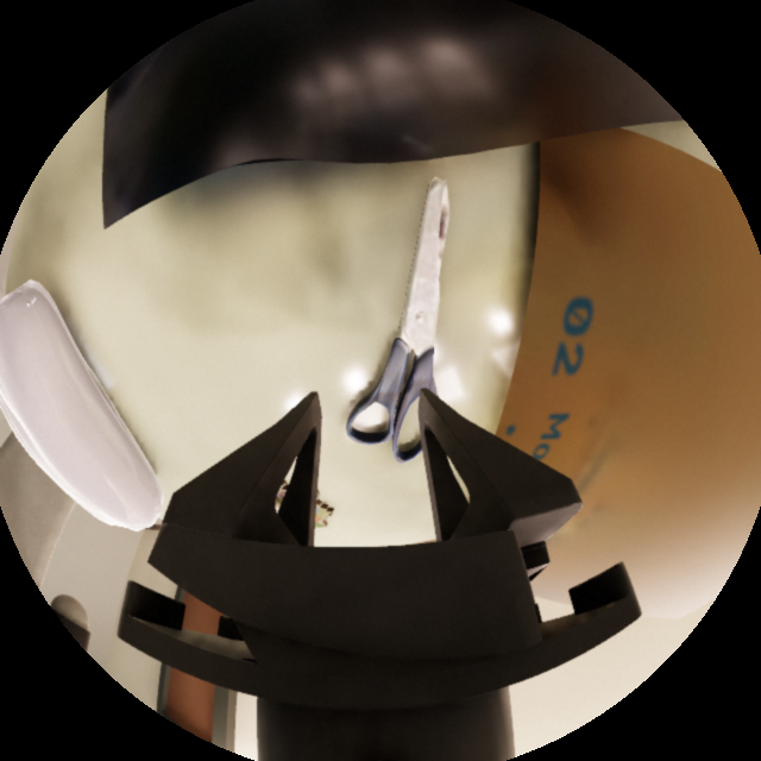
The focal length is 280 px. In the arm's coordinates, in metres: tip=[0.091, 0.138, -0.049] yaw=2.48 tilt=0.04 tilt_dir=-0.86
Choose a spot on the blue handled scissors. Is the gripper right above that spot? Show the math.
Blue handled scissors: pixel (423, 324)
Going straight down, the gripper lands at: (371, 350)
Gap right in the picture ~ 0.028 m
Gap up in the picture ~ 0.019 m
Picture right, in the arm's axes = (cos(yaw), sin(yaw)) = (cos(2.48), sin(2.48)) = (-0.789, 0.614)
Picture up, in the arm's axes = (-sin(yaw), cos(yaw)) = (-0.614, -0.789)
Move = gap right * picture right + gap up * picture up = 0.028 * (-0.789, 0.614) + 0.019 * (-0.614, -0.789) = (-0.034, 0.002) m
New position = tip + move = (0.091, 0.138) + (-0.034, 0.002) = (0.057, 0.140) m
Distance to move = sqrt((-0.034)**2 + 0.002**2) = 0.034 m
Lined up (within 0.02 m)? 0.034 >= 0.02, so no
